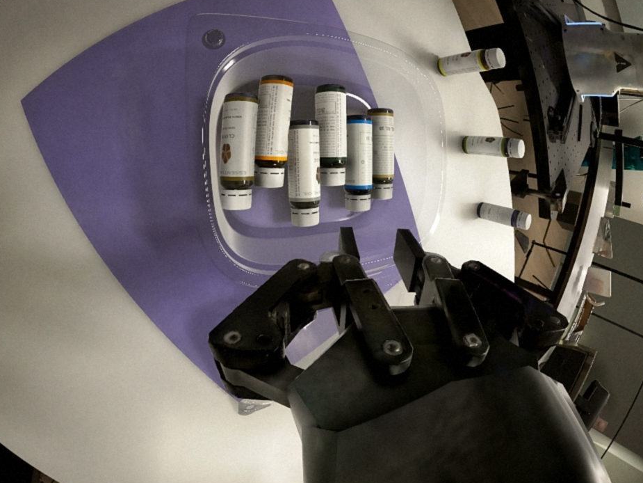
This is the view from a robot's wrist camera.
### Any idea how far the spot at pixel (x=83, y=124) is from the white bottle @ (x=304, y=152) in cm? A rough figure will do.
Around 16 cm.

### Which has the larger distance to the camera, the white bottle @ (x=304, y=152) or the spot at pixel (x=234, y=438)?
The spot at pixel (x=234, y=438).

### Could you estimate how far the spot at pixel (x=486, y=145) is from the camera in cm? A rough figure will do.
Around 27 cm.

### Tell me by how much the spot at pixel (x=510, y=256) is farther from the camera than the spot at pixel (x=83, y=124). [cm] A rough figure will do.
Around 32 cm.

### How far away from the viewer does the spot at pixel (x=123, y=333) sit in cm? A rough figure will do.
Around 18 cm.

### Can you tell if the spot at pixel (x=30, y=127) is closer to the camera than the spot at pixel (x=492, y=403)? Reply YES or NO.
NO.

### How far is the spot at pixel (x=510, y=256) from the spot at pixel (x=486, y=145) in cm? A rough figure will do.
Around 28 cm.

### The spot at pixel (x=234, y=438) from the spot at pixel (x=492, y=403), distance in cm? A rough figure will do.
Around 33 cm.

